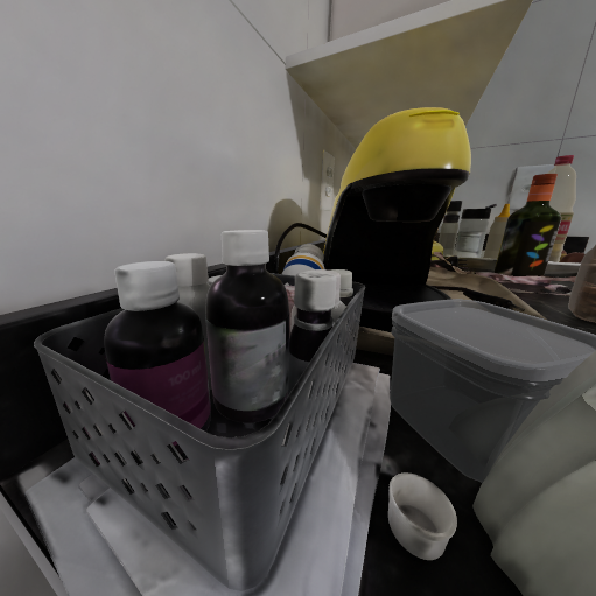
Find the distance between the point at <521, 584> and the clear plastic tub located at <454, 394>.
around 0.066 metres
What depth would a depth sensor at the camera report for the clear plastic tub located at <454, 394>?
around 0.145 metres
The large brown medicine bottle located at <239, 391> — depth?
around 0.147 metres
